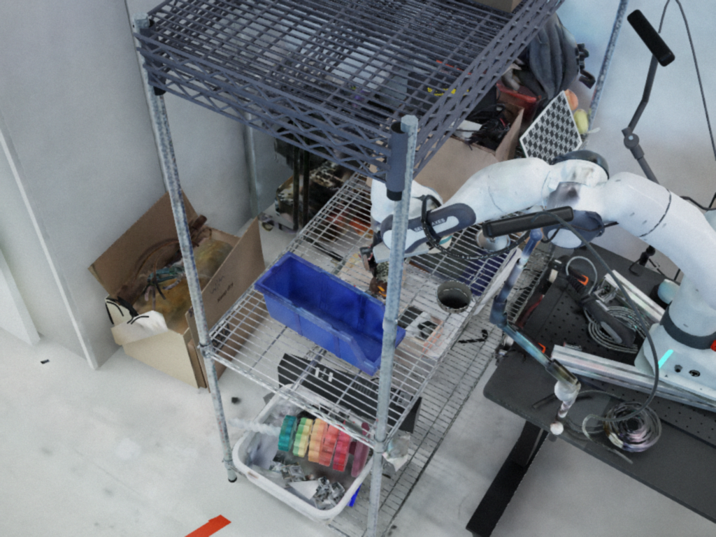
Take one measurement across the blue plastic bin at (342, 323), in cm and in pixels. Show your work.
Real size: about 17.2 cm
Opposite edges: (309, 339), (342, 280)
Size in pixels = sqrt((342 - 309)^2 + (339 - 280)^2) = 68 px
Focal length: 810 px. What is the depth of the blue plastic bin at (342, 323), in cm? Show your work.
Depth = focal length * real size / size in pixels = 810 * 17.2 / 68 = 204.9 cm
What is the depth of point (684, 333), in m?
1.772
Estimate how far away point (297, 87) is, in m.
1.304
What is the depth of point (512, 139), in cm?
236.2
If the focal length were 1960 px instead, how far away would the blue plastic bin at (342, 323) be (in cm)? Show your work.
Depth = focal length * real size / size in pixels = 1960 * 17.2 / 68 = 495.8 cm
